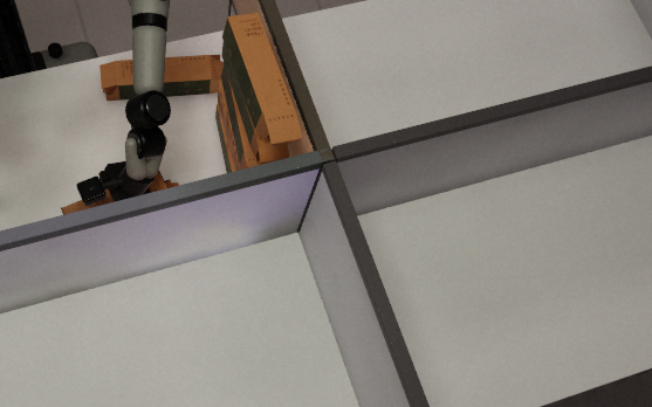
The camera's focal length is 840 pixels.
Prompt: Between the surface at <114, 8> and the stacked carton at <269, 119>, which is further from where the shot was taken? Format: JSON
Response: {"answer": "surface at <114, 8>"}

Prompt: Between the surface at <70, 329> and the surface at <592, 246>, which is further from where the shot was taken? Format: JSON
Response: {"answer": "surface at <592, 246>"}

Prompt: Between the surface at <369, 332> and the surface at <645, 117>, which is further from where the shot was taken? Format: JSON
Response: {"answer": "surface at <645, 117>"}

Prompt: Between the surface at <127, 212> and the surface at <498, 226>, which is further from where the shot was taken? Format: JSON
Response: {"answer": "surface at <498, 226>"}

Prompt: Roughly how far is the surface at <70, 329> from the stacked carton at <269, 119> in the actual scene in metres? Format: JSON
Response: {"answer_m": 0.60}

